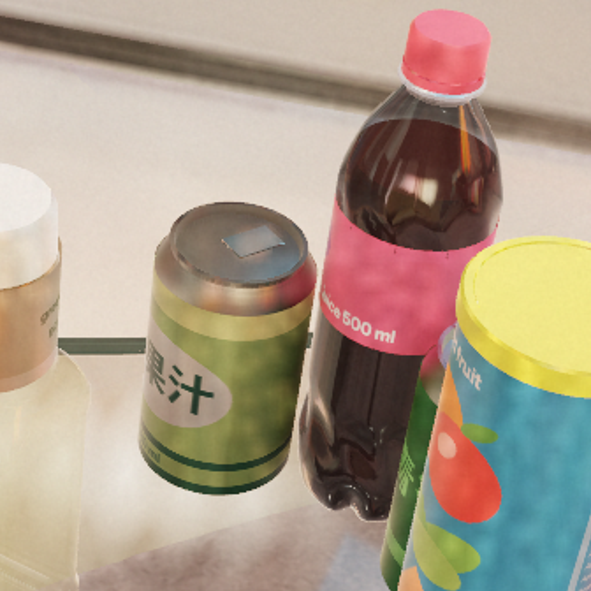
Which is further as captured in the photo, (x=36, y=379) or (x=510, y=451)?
(x=36, y=379)

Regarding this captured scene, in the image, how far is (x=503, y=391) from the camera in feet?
1.660

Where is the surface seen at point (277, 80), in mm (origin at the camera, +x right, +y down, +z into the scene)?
(-20, -228, 1758)

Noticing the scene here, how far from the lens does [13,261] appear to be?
52.0 centimetres

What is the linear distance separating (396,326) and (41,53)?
3.991ft

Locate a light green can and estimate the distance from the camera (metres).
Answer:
(231, 322), 0.651 metres

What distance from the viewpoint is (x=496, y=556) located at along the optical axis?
54.1 centimetres

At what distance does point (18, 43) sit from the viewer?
1.780 m

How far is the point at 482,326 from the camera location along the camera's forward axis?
502 mm

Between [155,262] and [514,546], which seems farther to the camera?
[155,262]

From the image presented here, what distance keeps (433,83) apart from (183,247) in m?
0.132

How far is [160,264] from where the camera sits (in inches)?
26.19

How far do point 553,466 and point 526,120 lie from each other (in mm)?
1262

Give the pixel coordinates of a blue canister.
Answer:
(544, 518)

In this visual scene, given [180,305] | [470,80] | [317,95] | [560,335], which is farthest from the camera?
[317,95]

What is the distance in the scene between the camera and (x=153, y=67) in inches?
69.77

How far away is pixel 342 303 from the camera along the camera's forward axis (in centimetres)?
64.7

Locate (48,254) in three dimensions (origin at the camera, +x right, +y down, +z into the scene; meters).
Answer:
(-0.079, -0.013, 0.531)

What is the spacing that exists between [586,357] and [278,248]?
0.668 feet
